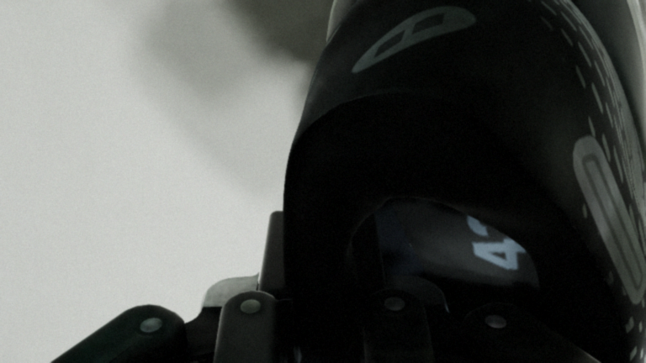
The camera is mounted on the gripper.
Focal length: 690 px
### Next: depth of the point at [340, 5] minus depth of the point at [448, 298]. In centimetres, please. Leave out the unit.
-3.6

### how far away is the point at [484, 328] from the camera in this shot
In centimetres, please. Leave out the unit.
12.8

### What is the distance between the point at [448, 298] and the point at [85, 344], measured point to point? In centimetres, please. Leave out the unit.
12.1

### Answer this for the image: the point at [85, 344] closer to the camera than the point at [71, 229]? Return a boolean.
true

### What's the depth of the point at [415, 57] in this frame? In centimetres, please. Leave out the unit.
11.2

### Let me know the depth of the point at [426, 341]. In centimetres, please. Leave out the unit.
12.5

